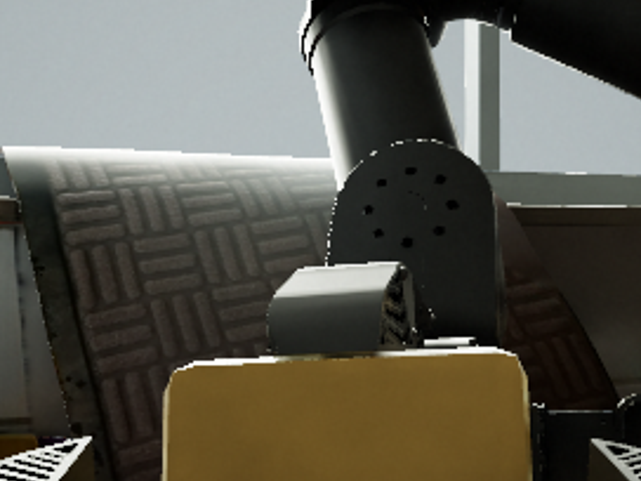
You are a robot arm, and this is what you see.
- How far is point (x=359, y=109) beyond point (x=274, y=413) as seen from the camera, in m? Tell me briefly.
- Something like 0.303 metres.
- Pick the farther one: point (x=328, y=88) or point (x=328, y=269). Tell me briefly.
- Point (x=328, y=88).
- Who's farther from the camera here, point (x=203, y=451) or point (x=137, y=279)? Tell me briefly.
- Point (x=137, y=279), by depth.
